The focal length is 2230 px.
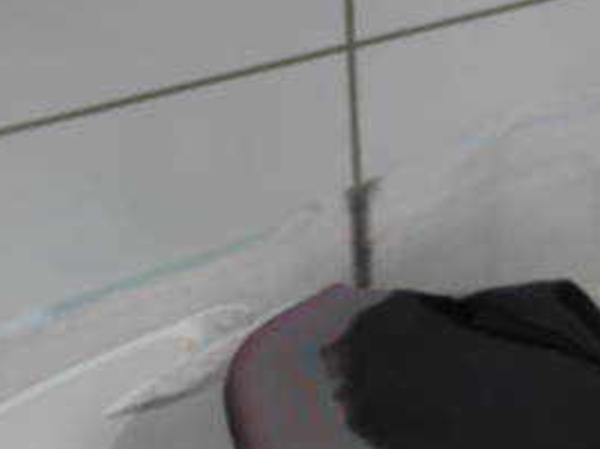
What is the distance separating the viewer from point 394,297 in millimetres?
1251

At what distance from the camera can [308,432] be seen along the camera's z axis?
3.927 feet

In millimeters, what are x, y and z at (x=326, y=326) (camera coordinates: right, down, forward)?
(15, 57, 1241)

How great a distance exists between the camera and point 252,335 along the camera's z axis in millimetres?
1246

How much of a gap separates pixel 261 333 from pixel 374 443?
4.03 inches

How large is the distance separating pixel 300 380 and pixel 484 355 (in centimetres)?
10.2

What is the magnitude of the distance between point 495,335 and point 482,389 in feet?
0.129

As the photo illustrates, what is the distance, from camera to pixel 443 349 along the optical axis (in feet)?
4.025

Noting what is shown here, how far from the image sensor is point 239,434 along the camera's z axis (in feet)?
3.978

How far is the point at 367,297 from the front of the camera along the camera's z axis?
125.6 centimetres

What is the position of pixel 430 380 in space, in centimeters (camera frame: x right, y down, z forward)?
(7.1, 8.5, 121.2)

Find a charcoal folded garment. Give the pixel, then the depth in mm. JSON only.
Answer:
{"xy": [553, 385], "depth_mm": 1213}

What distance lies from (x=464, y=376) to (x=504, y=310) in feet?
0.184

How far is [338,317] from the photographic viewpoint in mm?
1246

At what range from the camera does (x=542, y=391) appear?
47.61 inches
